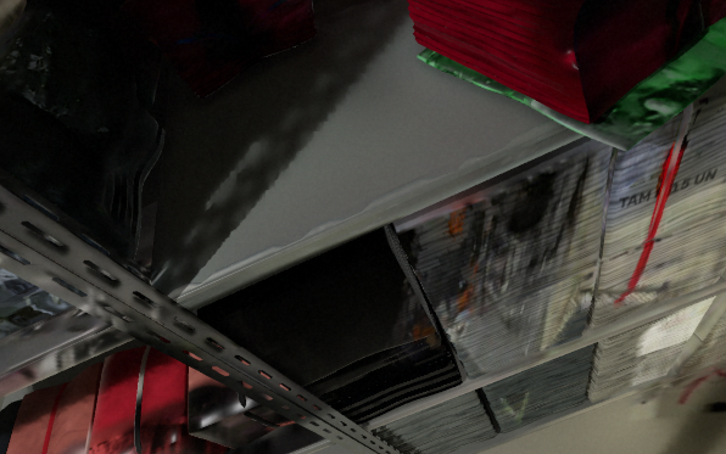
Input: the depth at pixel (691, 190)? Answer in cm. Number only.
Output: 47.7
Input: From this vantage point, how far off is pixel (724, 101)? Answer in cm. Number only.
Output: 38.5
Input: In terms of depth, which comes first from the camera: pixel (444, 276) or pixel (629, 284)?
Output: pixel (444, 276)
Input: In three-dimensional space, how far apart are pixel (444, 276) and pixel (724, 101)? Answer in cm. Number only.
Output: 29.9
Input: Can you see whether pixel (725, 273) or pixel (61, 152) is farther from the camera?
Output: pixel (725, 273)
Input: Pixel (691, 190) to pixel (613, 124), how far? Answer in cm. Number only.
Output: 24.5
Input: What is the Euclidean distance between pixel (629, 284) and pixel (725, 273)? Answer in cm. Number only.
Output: 20.5
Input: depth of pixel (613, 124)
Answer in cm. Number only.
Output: 31.6
